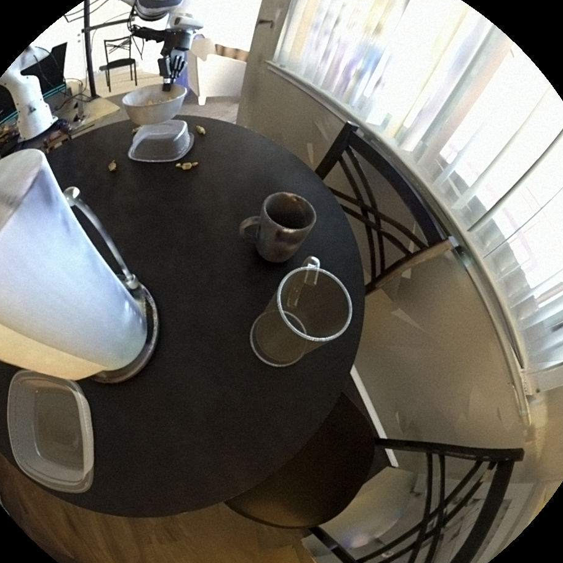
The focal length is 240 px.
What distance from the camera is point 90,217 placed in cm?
18.7

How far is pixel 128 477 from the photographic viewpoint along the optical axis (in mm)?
209

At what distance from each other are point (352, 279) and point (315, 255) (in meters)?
0.09

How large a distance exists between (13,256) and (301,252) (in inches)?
17.64

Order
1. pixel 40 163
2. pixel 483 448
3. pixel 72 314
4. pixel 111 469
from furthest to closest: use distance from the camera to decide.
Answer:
1. pixel 483 448
2. pixel 111 469
3. pixel 72 314
4. pixel 40 163

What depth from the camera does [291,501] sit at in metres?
0.45

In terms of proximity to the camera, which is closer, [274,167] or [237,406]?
[237,406]

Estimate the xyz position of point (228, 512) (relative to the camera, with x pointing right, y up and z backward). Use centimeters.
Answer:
(-22.6, -102.7, -68.9)

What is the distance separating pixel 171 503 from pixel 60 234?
36.6 centimetres

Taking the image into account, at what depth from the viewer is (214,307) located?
374 millimetres

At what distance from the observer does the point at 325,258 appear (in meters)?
0.49

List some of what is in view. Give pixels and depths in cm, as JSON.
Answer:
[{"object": "empty clear plastic container", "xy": [55, 432], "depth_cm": 19.3}, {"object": "white paper towel roll", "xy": [14, 271], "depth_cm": 7.1}, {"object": "chair", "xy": [395, 270], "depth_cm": 57.6}, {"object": "white bowl", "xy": [154, 112], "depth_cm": 39.4}, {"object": "clear glass mug", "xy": [303, 301], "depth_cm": 33.9}]

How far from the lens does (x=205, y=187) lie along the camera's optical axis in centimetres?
49.2

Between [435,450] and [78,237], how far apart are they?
2.680ft

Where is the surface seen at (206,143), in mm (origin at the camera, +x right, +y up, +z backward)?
(-209, 394, -578)

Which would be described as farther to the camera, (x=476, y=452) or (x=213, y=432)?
(x=476, y=452)

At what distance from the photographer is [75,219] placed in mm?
134

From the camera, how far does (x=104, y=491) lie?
7.14 inches
